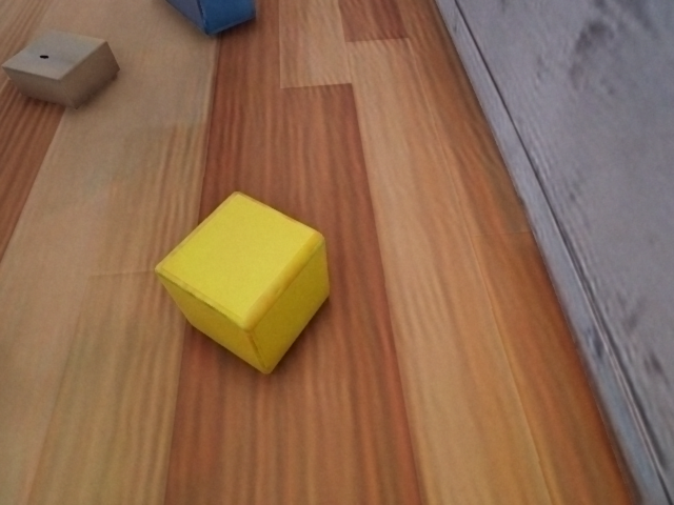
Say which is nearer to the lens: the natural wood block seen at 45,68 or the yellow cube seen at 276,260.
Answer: the yellow cube
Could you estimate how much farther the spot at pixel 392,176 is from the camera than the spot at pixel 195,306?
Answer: approximately 0.053 meters
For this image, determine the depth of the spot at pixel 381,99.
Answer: approximately 0.181 meters
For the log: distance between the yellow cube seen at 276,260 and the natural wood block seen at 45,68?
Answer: approximately 0.144 meters
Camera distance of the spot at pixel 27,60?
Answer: approximately 0.178 meters
